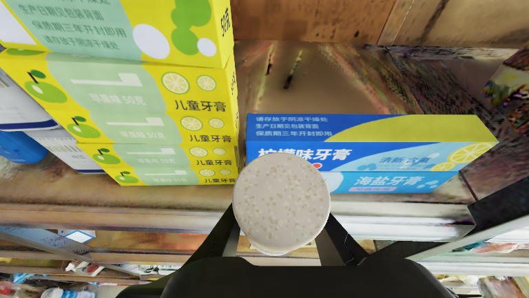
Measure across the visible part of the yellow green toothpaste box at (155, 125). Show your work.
Real size ≈ 14.8 cm
Endpoints: (67, 130), (239, 122)
Size in pixels = √((239 − 67)² + (130 − 122)²) = 172 px
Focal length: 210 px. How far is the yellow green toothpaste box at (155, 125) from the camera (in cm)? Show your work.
Distance = focal length × real size ÷ size in pixels = 210 × 14.8 ÷ 172 = 18.1 cm
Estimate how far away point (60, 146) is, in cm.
22.4
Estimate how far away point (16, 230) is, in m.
0.326
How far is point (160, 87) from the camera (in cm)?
14.2
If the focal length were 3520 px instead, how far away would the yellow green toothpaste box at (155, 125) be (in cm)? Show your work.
Distance = focal length × real size ÷ size in pixels = 3520 × 14.8 ÷ 172 = 302.9 cm
